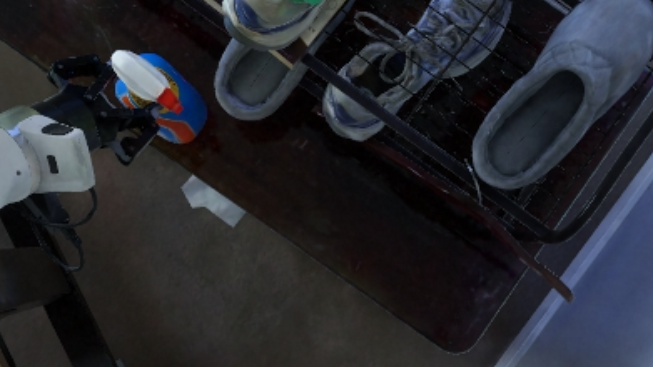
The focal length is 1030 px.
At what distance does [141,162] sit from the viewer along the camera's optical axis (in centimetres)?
222.6

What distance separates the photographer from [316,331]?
221.9cm

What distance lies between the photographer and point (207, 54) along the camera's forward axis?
1447 mm

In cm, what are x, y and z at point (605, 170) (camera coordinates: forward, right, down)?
(224.5, 60.7, -2.7)

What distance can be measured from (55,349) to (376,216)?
1049 millimetres

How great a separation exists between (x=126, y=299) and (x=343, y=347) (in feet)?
1.564

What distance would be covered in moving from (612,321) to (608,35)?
0.844m

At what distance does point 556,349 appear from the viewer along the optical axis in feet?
6.453

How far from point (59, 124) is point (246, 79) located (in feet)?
0.947

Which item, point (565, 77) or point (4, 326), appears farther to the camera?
point (4, 326)

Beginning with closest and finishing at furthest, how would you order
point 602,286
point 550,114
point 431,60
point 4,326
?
point 550,114 → point 431,60 → point 602,286 → point 4,326

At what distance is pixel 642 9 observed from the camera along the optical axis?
3.584ft

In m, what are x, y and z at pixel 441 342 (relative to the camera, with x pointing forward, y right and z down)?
(1.434, 0.160, 0.222)

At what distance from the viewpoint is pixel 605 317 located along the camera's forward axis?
1.836 metres

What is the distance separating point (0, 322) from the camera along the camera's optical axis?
2.206 m

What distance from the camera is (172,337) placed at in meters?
2.212

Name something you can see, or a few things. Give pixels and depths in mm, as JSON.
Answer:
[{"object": "wooden clothes hanger", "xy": [440, 189], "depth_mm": 1209}, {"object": "grey slipper", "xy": [627, 25], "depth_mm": 1084}]
